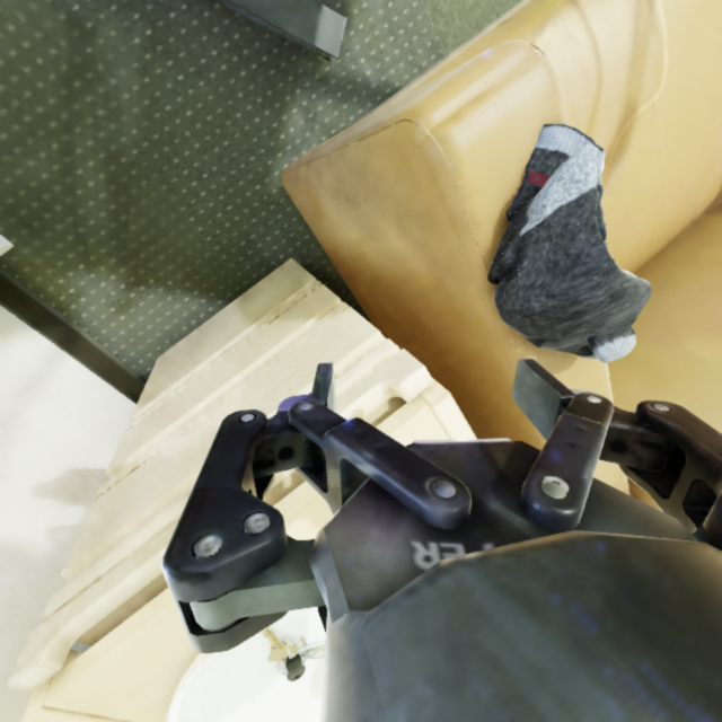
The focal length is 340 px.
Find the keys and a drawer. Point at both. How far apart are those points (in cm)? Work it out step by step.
Keys: at (292, 669), depth ≈ 31.1 cm
Drawer: at (221, 389), depth ≈ 45.5 cm
Offset across the image ≈ 27.0 cm
Depth offset = 45.5 − 31.1 = 14.4 cm
Total distance = √(offset across the image² + depth offset²) = √(27.0² + 14.4²) = 30.6 cm
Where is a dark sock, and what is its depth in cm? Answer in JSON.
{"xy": [552, 298], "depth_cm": 24.2}
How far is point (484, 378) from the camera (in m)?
0.43
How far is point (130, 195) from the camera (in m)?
0.71
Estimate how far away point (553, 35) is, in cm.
44.3
